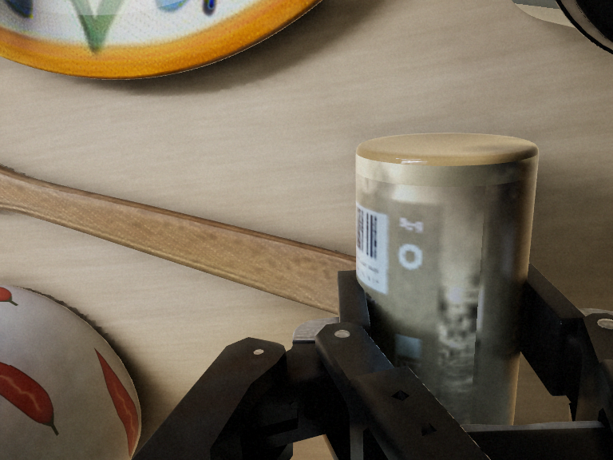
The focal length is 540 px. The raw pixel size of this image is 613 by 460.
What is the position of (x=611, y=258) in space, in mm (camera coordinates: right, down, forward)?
(112, 10, 198)

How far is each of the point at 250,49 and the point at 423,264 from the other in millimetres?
111

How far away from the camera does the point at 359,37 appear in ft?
0.61

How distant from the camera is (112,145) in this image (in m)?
0.23

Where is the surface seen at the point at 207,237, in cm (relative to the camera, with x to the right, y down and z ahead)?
(-4.1, 0.3, 22.2)

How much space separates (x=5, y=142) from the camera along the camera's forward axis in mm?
236

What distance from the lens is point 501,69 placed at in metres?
0.18

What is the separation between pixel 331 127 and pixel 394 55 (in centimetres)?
3.4

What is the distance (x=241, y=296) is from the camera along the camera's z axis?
24.1 centimetres

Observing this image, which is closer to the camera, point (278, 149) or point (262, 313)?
point (278, 149)

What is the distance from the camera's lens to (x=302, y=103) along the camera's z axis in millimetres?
200

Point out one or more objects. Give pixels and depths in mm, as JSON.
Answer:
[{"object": "wooden spoon", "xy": [274, 255], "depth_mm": 218}]

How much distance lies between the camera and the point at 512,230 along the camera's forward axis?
5.14 inches

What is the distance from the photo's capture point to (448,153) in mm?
127

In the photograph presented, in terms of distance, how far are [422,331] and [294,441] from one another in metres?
0.04

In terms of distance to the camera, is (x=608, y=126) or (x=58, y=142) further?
(x=58, y=142)

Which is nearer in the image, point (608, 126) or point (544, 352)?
point (544, 352)

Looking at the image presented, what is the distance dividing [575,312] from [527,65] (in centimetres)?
9.0
